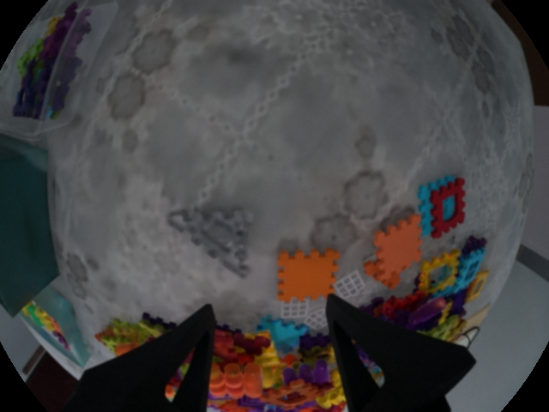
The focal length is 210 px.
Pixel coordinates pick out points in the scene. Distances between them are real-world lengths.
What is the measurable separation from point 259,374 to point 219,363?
0.114 feet

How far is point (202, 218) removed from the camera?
13.8 cm

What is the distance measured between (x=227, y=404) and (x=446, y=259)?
0.322 metres

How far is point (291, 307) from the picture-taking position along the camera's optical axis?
0.168 metres

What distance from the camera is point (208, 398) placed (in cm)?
14.1

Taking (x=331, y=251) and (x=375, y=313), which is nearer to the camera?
(x=331, y=251)

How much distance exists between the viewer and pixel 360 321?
0.064 meters

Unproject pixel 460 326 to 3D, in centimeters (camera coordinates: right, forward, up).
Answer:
(24.9, 17.0, -16.2)

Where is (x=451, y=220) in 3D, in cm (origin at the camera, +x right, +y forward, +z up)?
(16.1, 14.4, -1.3)

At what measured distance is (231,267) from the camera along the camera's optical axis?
0.150 metres

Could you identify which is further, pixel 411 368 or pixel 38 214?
pixel 38 214

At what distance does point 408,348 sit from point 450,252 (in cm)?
17.5

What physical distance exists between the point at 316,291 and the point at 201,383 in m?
0.112

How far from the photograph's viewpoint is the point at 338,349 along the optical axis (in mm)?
79

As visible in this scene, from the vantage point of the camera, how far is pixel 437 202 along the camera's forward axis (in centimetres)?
13.7

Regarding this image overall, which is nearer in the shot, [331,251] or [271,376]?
[331,251]

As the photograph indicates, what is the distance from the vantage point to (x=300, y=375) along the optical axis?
5.80 inches
